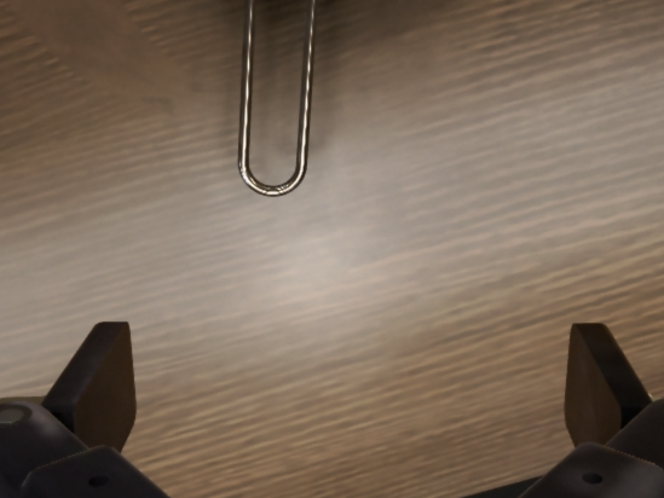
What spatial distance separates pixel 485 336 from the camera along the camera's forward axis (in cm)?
35.8

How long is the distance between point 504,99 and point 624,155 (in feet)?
0.158

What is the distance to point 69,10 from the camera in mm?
322

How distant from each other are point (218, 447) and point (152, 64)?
5.94 inches

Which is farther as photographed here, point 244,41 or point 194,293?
point 194,293

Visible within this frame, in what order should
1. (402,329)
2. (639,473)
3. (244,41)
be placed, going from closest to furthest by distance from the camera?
(639,473) → (244,41) → (402,329)

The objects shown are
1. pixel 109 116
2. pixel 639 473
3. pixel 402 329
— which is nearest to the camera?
pixel 639 473

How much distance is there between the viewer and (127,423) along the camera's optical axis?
0.181m

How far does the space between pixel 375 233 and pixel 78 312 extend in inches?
4.56

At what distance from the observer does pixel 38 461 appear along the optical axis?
0.128 m

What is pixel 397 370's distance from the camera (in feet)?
1.190

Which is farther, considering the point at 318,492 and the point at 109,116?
the point at 318,492

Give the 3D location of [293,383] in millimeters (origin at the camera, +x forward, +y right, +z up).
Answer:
(365, -15, -52)

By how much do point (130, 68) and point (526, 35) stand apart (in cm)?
13.7

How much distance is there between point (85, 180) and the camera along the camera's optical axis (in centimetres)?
34.1

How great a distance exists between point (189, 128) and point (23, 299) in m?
0.092

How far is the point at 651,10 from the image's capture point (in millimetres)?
319

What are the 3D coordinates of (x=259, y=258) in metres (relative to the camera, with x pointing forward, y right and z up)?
(0.349, -0.027, -0.003)

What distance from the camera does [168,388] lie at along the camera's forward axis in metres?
0.367

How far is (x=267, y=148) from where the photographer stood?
0.336 meters

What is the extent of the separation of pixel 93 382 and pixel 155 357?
20.7 centimetres

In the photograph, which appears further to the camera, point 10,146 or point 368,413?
point 368,413

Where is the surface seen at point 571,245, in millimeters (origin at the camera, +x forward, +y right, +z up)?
(346, 88, 1)
